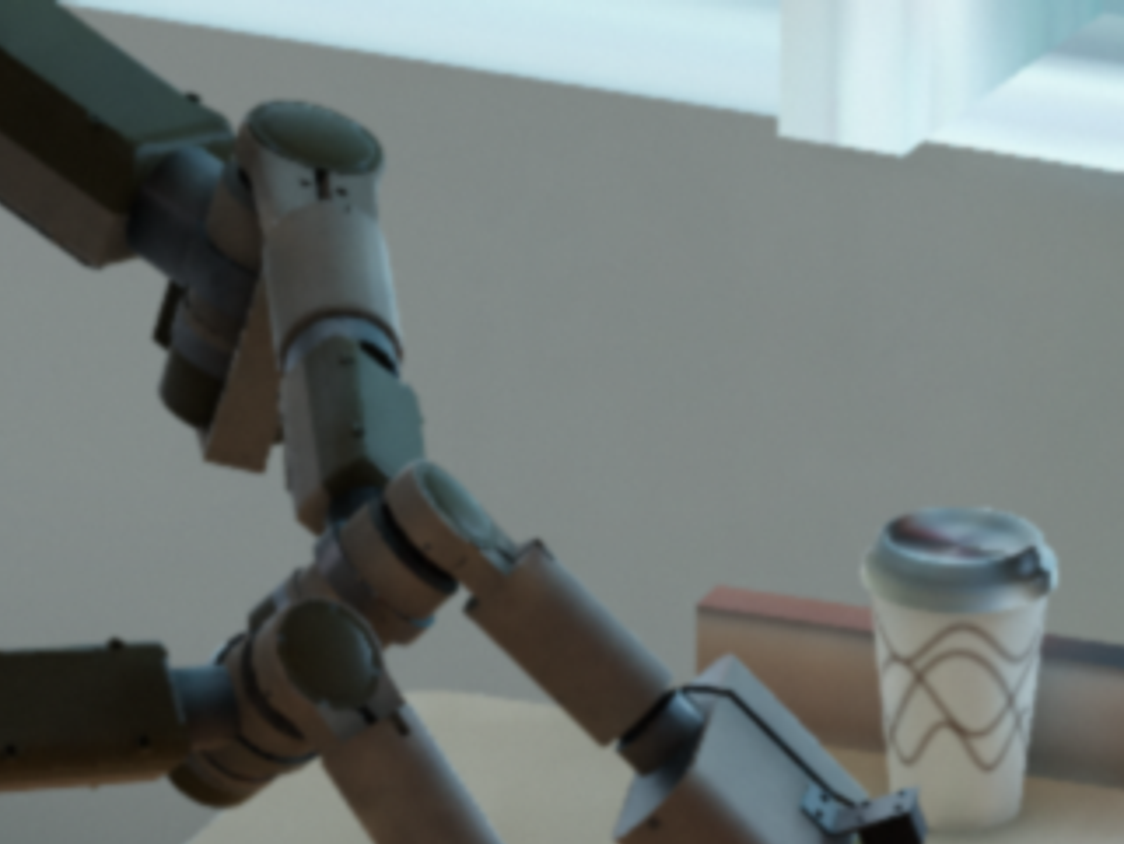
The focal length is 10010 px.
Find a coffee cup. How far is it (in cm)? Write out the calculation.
Pixel: (982, 691)
Endpoints: (883, 712), (1032, 712)
Apparent size = 1032 - 883 = 149 px
Physical size ~ 7.2 cm
Depth = focal length * physical size / apparent size = 10010 * 7.2 / 149 = 483.7 cm
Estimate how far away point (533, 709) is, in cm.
500.9
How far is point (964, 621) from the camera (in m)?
4.817
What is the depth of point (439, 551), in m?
4.022
